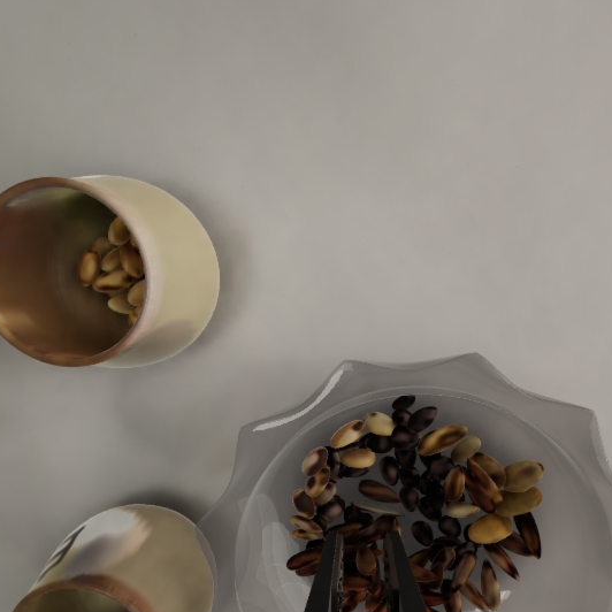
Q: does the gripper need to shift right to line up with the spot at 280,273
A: No.
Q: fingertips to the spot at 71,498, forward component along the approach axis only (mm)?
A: Around 37 millimeters.
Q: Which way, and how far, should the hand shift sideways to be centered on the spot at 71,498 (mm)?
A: Left by 158 millimeters.
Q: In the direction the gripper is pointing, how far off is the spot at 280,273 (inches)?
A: Around 0.4 inches.
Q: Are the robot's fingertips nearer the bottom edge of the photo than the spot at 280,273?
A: Yes.
